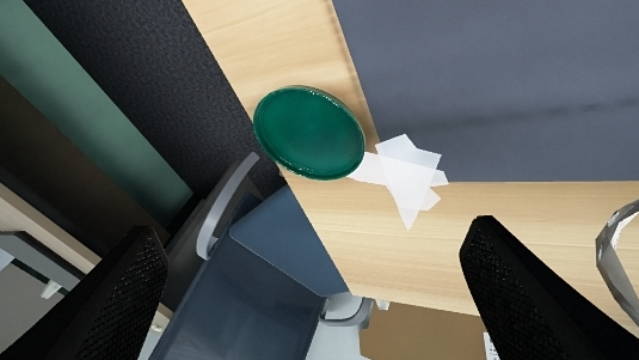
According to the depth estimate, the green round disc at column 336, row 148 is twenty-four centimetres from the camera.
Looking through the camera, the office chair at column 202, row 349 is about ninety-four centimetres away.
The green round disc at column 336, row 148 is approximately nine centimetres in width.
